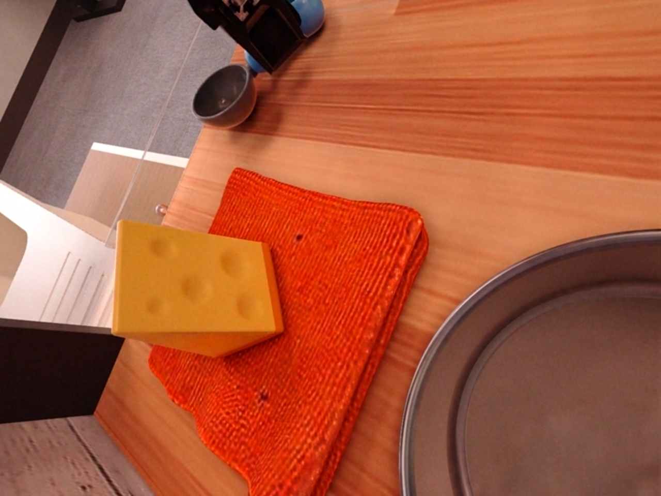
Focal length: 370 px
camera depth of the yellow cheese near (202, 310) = 0.122 m.
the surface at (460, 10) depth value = 0.147 m.
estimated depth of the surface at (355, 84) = 0.165 m.
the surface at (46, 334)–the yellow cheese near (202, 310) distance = 0.107 m.
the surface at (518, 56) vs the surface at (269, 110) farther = The surface at (269, 110).
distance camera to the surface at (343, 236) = 0.138 m.
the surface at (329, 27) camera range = 0.185 m.
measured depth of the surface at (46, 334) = 0.174 m.
